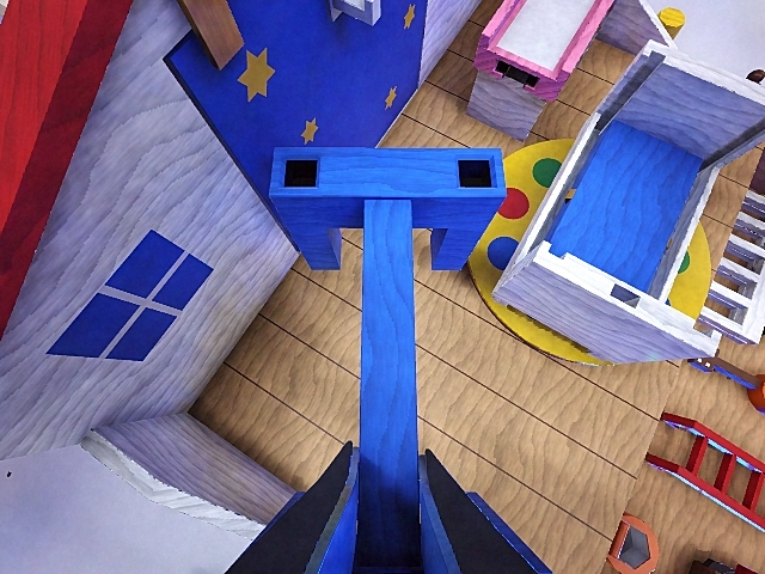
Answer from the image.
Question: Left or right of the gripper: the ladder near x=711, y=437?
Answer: right

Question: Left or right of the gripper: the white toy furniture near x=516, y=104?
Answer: right

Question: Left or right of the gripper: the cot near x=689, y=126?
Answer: right

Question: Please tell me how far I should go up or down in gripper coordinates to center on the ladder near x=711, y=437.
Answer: down by 6.2 centimetres

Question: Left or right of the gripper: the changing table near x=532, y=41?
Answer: right

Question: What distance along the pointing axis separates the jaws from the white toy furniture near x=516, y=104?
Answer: around 13.1 centimetres

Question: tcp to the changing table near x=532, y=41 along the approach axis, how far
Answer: around 11.6 centimetres

